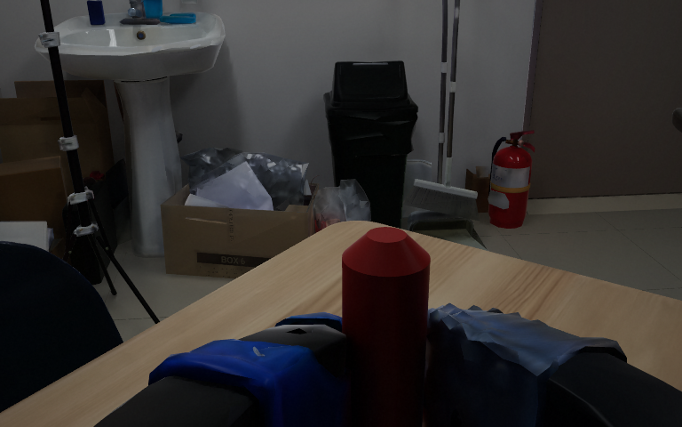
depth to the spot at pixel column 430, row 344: 6.4 cm
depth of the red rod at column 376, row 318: 5.8 cm
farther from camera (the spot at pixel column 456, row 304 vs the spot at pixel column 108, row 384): The spot at pixel column 456, row 304
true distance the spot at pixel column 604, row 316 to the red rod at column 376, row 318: 50.9 cm
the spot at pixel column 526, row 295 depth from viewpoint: 54.9 cm
